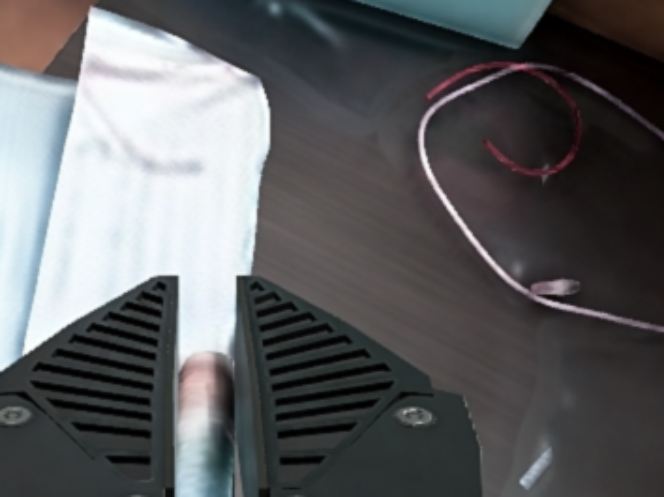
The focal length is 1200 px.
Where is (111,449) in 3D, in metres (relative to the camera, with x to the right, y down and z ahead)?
(-0.028, 0.026, 0.151)

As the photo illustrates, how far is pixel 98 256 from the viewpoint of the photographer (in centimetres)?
23.3

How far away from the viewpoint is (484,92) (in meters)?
0.373

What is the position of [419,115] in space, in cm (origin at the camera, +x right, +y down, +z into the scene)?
(2.5, -3.9, 35.9)

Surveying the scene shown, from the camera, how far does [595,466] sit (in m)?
0.311

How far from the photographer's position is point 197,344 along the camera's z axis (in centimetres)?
21.9

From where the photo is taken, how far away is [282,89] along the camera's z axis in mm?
347

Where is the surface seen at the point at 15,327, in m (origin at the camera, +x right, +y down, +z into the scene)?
(-0.072, 0.018, 0.268)

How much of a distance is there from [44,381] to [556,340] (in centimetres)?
19.1

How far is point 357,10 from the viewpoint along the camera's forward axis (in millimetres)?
376

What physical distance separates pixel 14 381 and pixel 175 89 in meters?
0.110

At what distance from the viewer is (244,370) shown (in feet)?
0.597

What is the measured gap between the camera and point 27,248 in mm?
282

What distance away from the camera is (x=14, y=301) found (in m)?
0.272
